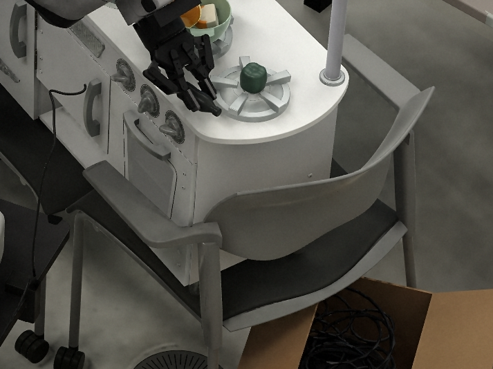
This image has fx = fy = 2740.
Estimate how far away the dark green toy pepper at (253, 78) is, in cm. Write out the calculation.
Physical size ≈ 5.2 cm
Endpoints: (253, 62), (253, 93)
Apparent size = 93 - 62 = 31 px
Depth = focal length × physical size / apparent size = 2740 × 5.2 / 31 = 459.6 cm
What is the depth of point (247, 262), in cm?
491.4
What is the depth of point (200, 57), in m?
4.51
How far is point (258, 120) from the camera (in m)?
4.52
